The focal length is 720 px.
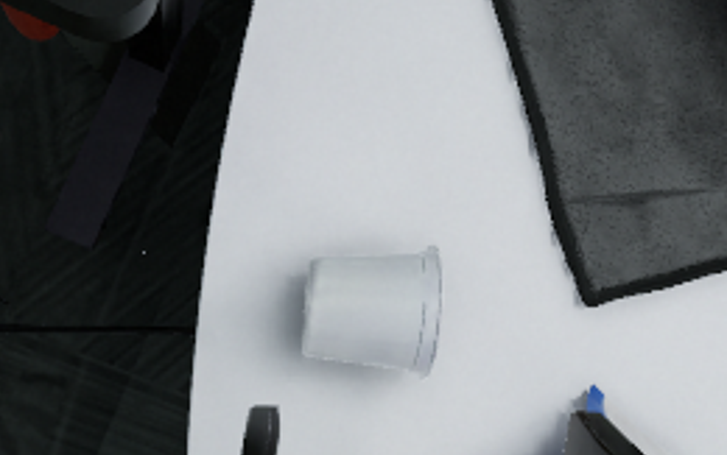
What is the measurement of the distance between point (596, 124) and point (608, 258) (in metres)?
0.059

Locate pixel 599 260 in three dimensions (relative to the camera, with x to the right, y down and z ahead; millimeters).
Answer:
(100, 15, 316)

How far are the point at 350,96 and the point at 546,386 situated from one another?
5.77 inches

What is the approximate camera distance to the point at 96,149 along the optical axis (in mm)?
921

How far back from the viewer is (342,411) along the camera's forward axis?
28.2 cm

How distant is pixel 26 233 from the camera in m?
0.955

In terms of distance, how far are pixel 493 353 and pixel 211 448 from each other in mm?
122

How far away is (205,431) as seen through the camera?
268 millimetres

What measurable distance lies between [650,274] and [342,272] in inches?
5.77

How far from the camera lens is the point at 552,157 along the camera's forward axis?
320mm

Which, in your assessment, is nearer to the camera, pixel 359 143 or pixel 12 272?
pixel 359 143

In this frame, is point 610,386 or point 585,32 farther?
point 585,32

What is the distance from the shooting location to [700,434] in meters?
0.318

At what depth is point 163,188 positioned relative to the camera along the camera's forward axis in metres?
1.012

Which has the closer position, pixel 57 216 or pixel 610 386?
pixel 610 386

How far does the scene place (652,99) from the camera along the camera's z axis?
0.338 metres

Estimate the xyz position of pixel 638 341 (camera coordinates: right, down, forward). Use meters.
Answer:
(0.118, 0.051, 0.319)
